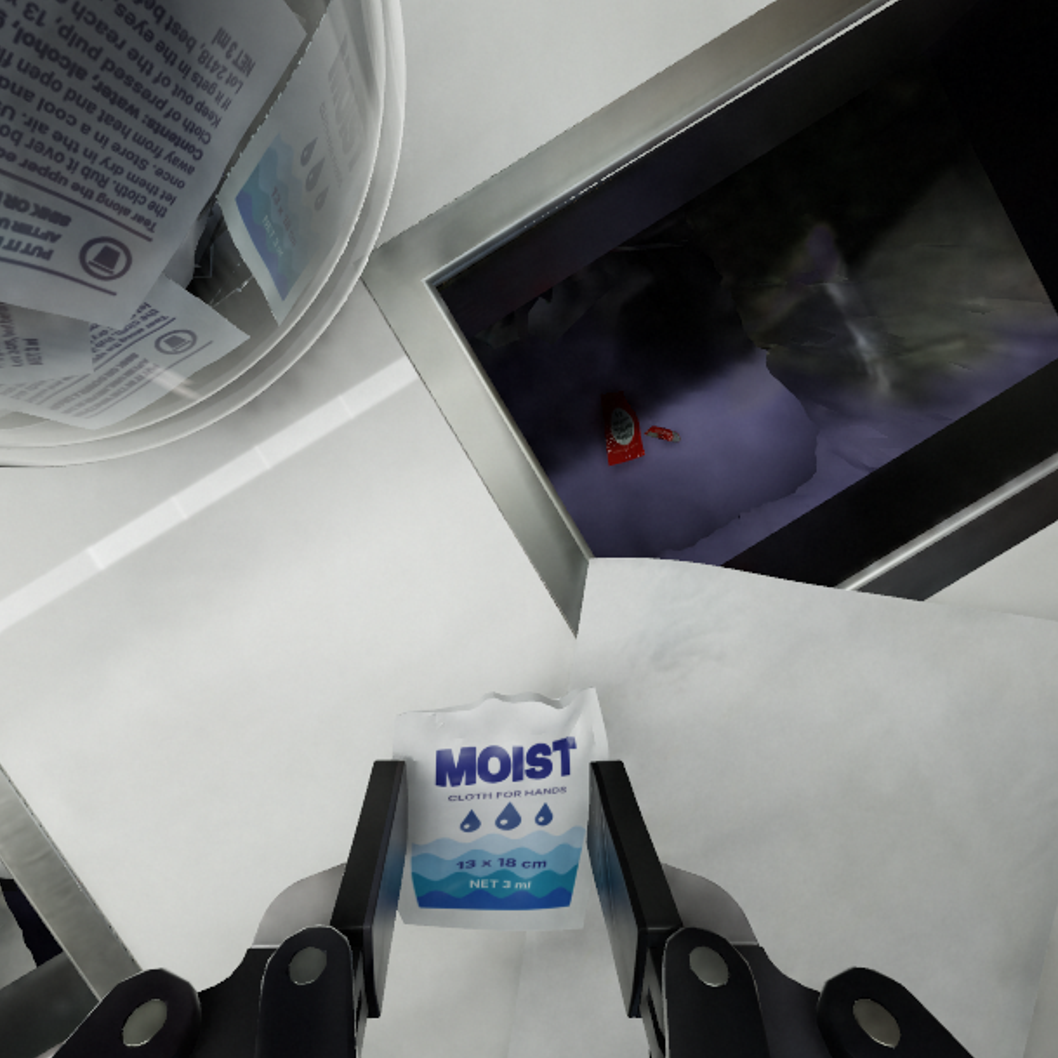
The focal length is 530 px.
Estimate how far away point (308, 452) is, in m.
0.167
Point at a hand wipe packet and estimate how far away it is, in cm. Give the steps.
Position in the image: (482, 822)
Opposite edges: (499, 693), (507, 931)
Size in the image = √((507 - 499)² + (931 - 693)²) = 238 px
Real size ≈ 5.3 cm
Distance from the camera = focal length × real size / size in the image = 530 × 5.3 / 238 = 11.8 cm
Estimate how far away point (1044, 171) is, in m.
0.223
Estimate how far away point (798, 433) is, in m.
0.535
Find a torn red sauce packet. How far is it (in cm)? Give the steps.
Position in the image: (628, 449)
Opposite edges: (617, 392), (626, 461)
Size in the image = √((626 - 617)² + (461 - 392)²) = 70 px
Real size ≈ 6.9 cm
Distance from the camera = focal length × real size / size in the image = 530 × 6.9 / 70 = 52.2 cm
